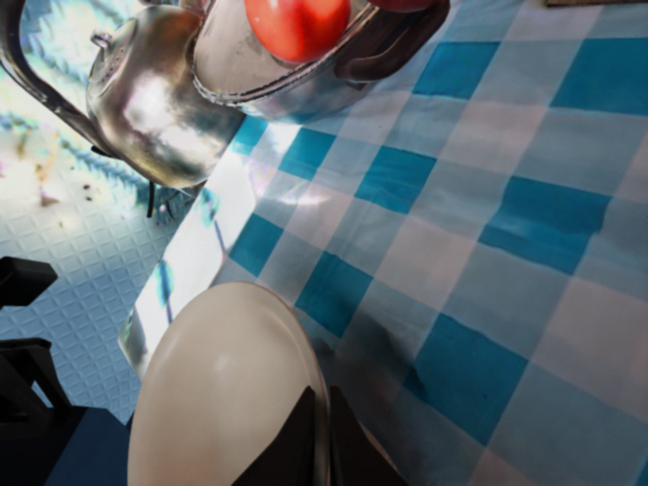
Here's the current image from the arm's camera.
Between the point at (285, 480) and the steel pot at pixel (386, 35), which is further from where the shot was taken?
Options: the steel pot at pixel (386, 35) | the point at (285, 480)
the steel pot at pixel (386, 35)
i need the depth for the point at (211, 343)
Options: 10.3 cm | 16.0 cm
16.0 cm
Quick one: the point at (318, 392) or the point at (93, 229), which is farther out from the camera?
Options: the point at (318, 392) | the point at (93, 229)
the point at (93, 229)
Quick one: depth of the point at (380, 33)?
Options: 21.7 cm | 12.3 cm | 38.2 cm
21.7 cm
